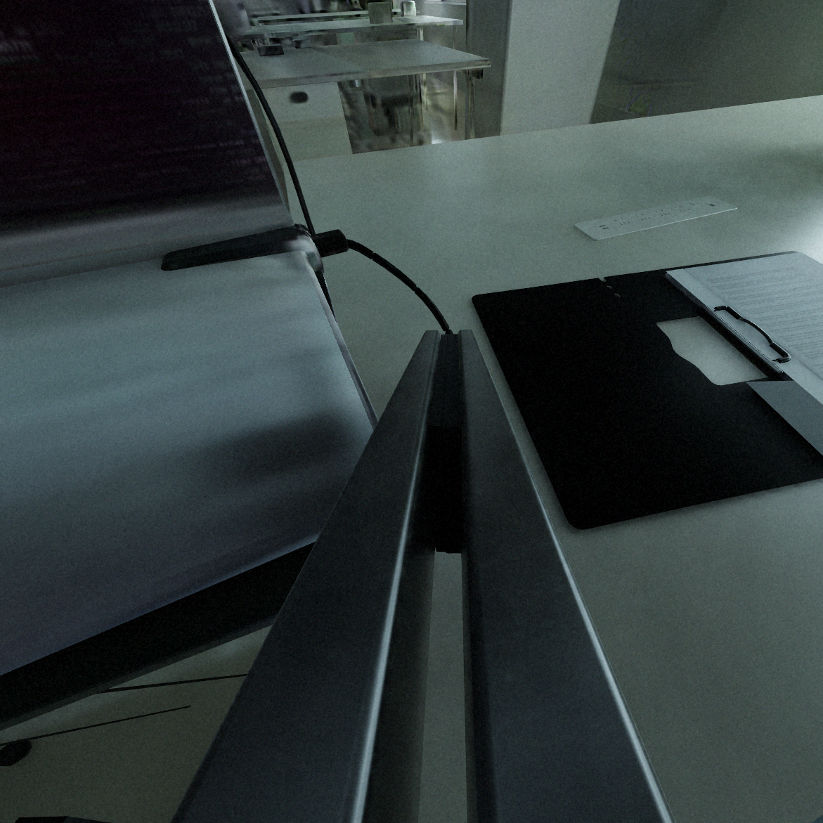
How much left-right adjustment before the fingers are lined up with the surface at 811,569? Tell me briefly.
9.9 inches right to line up with the surface at 811,569.
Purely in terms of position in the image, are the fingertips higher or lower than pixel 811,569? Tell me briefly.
In the image, the fingertips appear higher than pixel 811,569.
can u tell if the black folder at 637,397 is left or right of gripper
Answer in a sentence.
The answer is right.
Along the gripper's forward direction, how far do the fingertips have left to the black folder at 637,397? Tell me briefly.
Estimated 7.5 inches.
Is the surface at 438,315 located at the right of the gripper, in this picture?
No
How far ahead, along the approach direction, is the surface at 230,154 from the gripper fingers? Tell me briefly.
Estimated 6.6 inches.
